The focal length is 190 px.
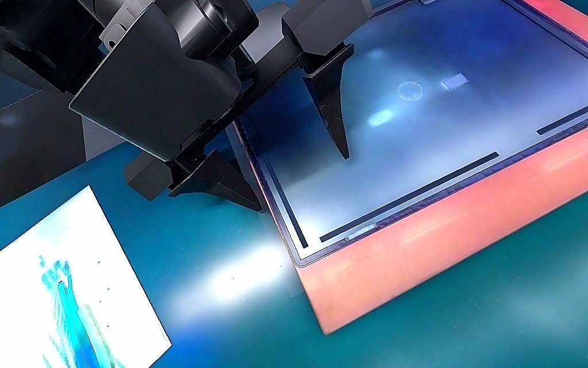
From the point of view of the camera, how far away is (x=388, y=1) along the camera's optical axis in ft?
4.445

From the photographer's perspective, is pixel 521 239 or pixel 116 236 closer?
pixel 521 239

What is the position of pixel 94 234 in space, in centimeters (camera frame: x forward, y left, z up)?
(20.8, 21.7, -5.5)

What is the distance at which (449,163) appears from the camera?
172 millimetres

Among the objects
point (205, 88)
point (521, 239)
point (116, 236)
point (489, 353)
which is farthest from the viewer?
point (116, 236)

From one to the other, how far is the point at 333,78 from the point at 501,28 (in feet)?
0.848

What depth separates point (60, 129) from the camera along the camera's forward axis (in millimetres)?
445

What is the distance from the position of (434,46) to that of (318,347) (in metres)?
0.326

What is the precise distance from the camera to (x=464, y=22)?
22.4 centimetres

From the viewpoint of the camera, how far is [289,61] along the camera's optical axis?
0.404 ft

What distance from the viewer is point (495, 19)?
8.67 inches

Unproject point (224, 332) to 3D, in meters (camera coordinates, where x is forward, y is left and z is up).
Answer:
(0.167, 0.061, -0.129)

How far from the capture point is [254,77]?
126 millimetres

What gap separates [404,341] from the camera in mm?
152

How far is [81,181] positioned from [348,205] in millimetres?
315

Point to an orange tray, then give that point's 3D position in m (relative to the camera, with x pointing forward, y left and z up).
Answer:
[512,209], at (0.157, -0.179, -0.020)

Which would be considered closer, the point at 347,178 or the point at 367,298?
the point at 367,298

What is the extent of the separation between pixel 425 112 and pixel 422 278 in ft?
0.503
